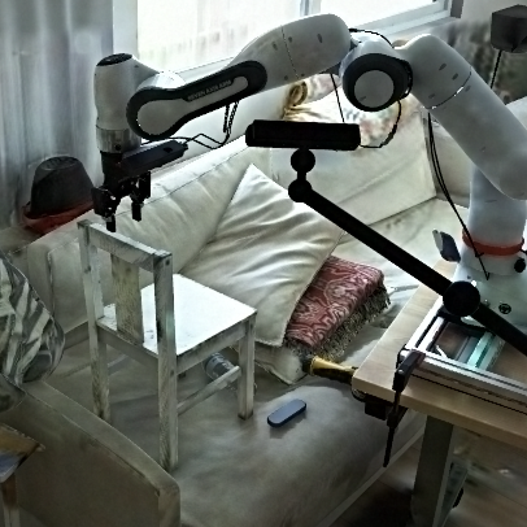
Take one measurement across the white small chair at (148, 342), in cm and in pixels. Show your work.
Physical size ≈ 38.3 cm
Endpoints: (89, 348), (255, 333)
Apparent size = √((255 − 89)² + (348 − 333)²) = 167 px
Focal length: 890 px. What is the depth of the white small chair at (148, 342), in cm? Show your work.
Depth = focal length × physical size / apparent size = 890 × 38.3 / 167 = 204.1 cm
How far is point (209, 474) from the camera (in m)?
1.94
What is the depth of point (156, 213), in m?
2.35
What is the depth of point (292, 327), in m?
2.31
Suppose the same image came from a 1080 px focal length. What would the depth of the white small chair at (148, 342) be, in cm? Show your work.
Depth = focal length × physical size / apparent size = 1080 × 38.3 / 167 = 247.7 cm
